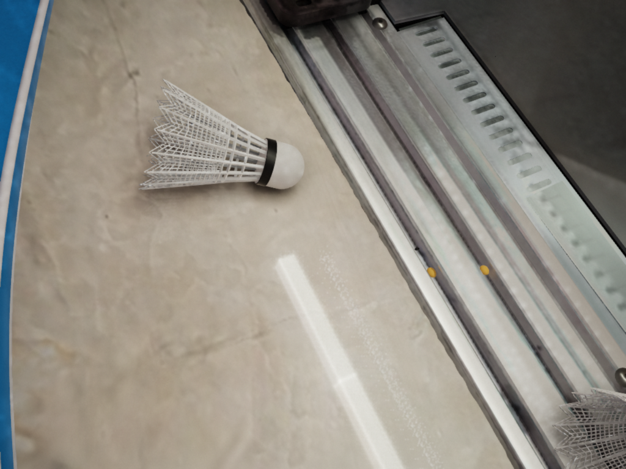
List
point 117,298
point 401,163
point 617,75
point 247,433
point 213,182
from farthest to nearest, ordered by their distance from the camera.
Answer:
1. point 617,75
2. point 401,163
3. point 213,182
4. point 117,298
5. point 247,433

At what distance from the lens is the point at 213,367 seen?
32.1cm

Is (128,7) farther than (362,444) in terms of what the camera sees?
Yes

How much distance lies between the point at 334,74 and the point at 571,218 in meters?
0.175

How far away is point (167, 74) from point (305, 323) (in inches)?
7.31

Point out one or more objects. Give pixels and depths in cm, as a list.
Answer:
- white shuttlecock [616,399]: 31.8 cm

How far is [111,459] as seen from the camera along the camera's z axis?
29.2 centimetres

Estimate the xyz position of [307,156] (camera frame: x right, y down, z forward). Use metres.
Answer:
(-0.003, -0.047, 0.398)

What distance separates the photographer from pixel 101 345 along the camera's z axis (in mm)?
318

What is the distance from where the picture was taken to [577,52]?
0.483 meters

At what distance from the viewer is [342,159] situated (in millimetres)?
402

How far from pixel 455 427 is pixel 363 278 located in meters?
0.089

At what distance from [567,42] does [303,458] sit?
0.359 metres

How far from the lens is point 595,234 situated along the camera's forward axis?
0.398 meters

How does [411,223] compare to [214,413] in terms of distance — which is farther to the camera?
[411,223]

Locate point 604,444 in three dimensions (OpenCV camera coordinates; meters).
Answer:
(0.149, 0.107, 0.338)

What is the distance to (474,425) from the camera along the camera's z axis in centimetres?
32.6

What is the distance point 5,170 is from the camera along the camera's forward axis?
0.236 meters
